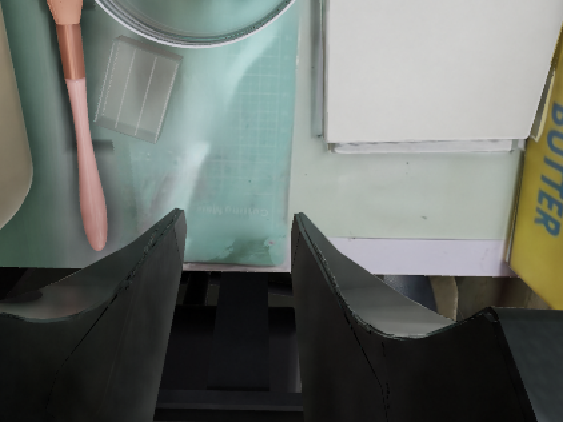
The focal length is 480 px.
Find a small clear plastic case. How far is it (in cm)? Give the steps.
Location: (147, 79)
Opposite edges: (123, 133), (149, 45)
Size in the image = √((149 - 123)² + (133 - 45)²) = 92 px
True size ≈ 5.3 cm
Distance = focal length · true size / size in the image = 480 · 5.3 / 92 = 27.7 cm
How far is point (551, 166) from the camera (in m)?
0.265
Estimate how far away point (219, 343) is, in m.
0.438
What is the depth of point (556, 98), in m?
0.256
